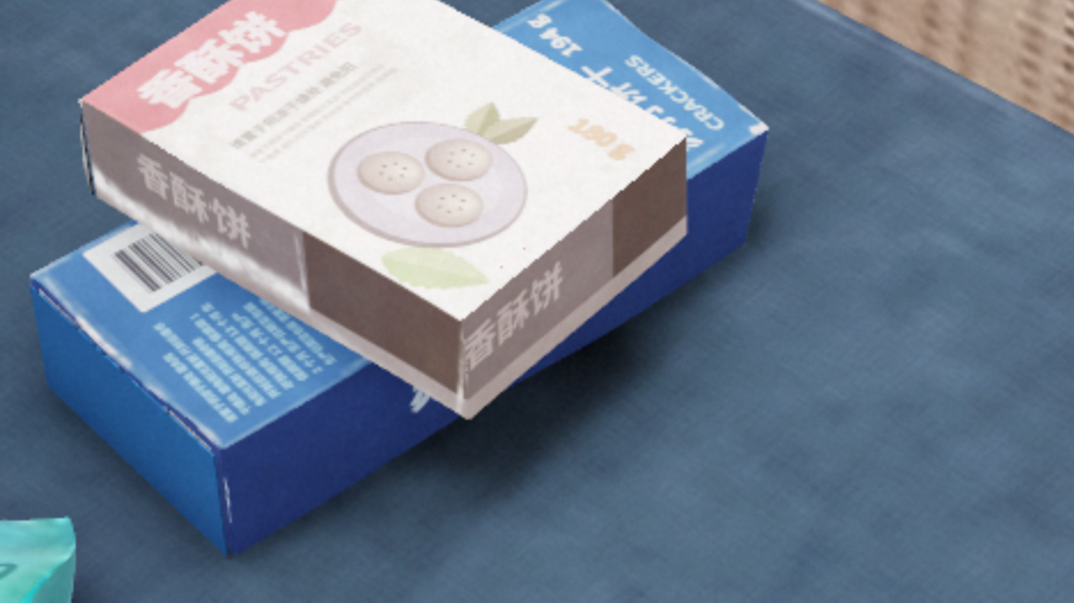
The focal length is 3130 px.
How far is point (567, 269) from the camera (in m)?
0.892
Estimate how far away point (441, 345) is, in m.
0.870
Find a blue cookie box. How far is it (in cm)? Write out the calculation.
Pixel: (271, 416)
Edges: (32, 300), (348, 488)
Size in pixels = sqrt((348 - 32)^2 + (488 - 300)^2) = 368 px
Real size ≈ 10.9 cm
Depth = focal length * real size / size in pixels = 3130 * 10.9 / 368 = 92.7 cm
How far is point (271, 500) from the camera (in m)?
0.901
